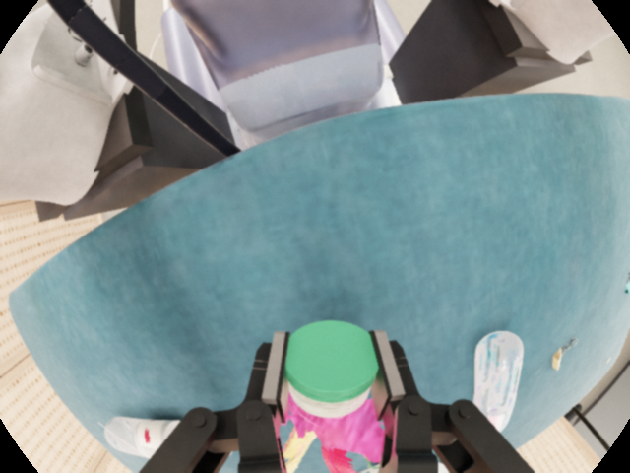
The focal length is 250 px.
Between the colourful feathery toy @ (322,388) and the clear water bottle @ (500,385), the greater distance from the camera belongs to the clear water bottle.
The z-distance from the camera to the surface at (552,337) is 8.4 inches.
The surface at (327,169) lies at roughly 6.7 inches from the camera.
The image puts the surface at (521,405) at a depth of 9.6 inches.
